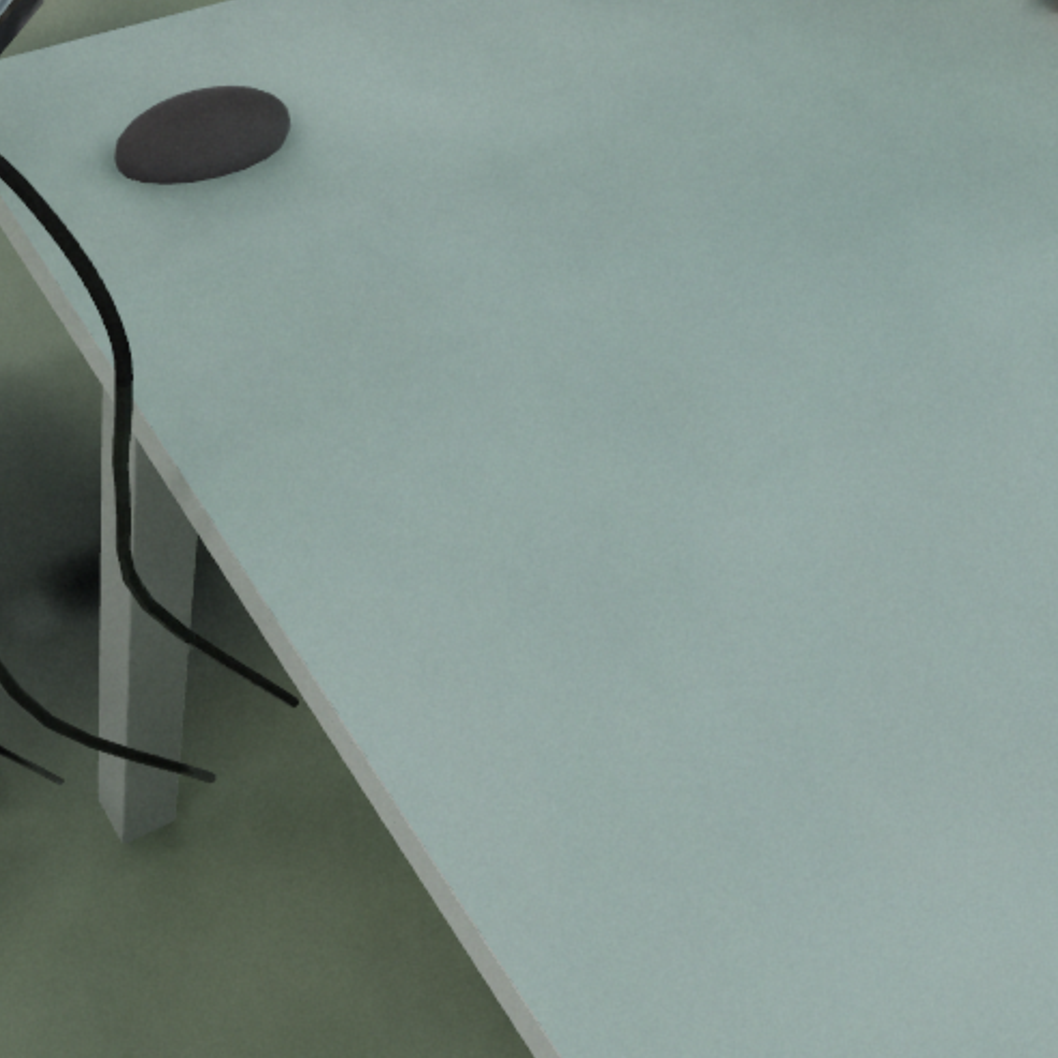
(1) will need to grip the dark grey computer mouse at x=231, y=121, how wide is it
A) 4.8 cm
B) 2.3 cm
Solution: A
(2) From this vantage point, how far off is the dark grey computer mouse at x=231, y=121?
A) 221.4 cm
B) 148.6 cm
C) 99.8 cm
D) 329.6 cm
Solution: C
